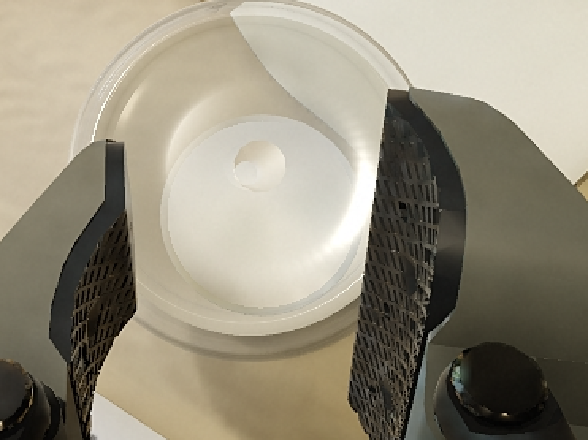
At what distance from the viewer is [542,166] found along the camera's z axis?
0.296ft

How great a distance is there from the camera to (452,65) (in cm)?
33.1

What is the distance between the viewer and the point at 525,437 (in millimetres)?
75

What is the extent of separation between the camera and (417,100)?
0.10m

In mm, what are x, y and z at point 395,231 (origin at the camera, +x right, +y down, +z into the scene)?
(12, 1, 105)

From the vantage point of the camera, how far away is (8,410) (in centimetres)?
8.0

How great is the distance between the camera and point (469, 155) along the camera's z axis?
9.0 cm

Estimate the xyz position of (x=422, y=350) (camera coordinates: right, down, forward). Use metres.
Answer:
(0.013, 0.013, 0.091)

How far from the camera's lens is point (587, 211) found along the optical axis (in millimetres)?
87

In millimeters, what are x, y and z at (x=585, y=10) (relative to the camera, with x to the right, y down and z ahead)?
(107, -77, 332)

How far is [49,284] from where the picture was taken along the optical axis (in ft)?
0.33

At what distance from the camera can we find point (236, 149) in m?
0.29
